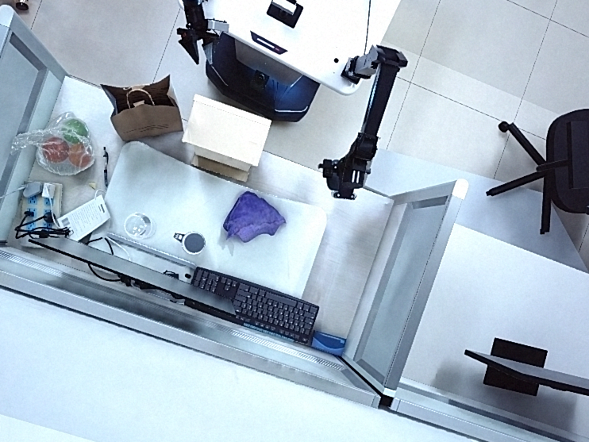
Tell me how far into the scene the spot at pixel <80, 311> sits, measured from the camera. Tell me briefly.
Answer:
4.1 ft.
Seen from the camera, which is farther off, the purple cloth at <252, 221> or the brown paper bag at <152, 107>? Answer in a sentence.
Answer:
I'd go with the purple cloth.
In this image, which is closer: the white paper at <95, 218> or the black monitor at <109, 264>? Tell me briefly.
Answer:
Should be the black monitor.
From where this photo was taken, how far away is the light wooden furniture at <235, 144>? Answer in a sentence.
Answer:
The light wooden furniture at <235, 144> sits about 4.1 ft away.
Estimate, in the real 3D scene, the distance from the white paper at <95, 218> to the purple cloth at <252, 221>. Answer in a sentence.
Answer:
It comes to 1.7 ft.
